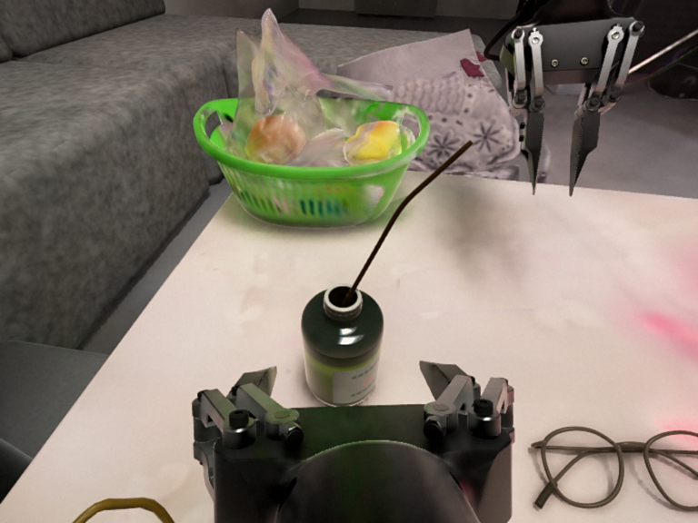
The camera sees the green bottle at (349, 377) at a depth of 250 mm.
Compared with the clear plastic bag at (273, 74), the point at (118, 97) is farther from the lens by 590 mm.
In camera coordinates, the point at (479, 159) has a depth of 1071 mm.
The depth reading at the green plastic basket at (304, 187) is 392 mm.
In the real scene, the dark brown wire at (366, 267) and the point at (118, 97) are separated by 980 mm, point to point.
